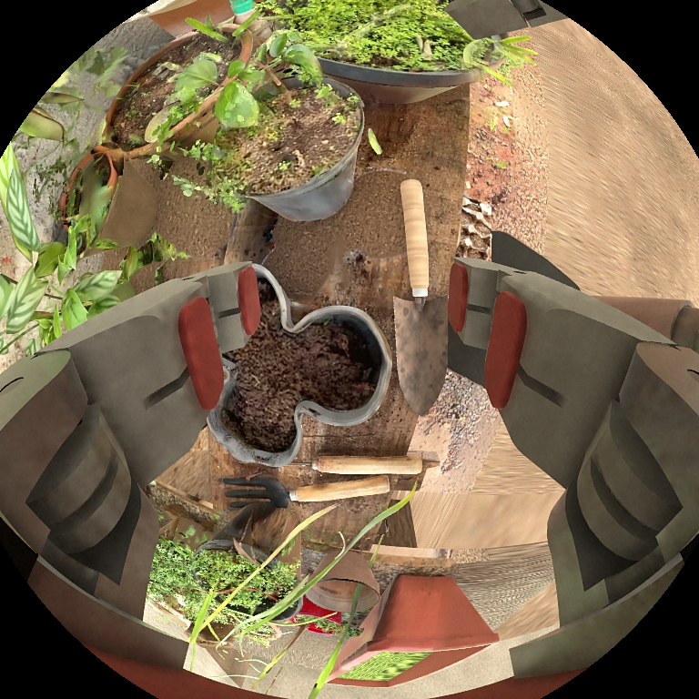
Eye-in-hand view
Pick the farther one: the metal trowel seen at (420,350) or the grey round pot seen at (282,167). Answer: The metal trowel.
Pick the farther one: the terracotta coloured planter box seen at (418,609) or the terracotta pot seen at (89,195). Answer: The terracotta coloured planter box.
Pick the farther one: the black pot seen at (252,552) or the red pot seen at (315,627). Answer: The red pot.
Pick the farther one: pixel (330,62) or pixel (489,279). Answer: Pixel (330,62).
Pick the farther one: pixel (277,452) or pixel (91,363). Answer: Pixel (277,452).
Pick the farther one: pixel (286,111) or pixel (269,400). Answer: Pixel (269,400).
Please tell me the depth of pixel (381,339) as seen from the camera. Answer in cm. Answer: 23.9 cm.
